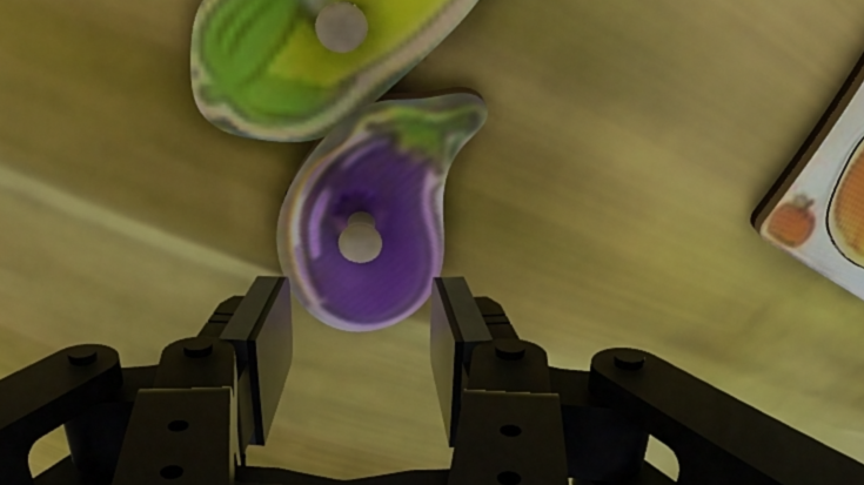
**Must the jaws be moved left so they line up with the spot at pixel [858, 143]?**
No

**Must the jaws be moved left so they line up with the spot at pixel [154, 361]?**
Yes

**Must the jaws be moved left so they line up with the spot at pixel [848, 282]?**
No

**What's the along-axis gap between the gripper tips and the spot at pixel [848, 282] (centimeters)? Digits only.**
3.5

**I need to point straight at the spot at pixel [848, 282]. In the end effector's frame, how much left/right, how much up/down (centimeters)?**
right 16.7, down 1.1

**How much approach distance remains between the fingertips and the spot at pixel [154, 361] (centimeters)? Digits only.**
5.6

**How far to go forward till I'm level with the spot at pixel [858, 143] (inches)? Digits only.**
0.7

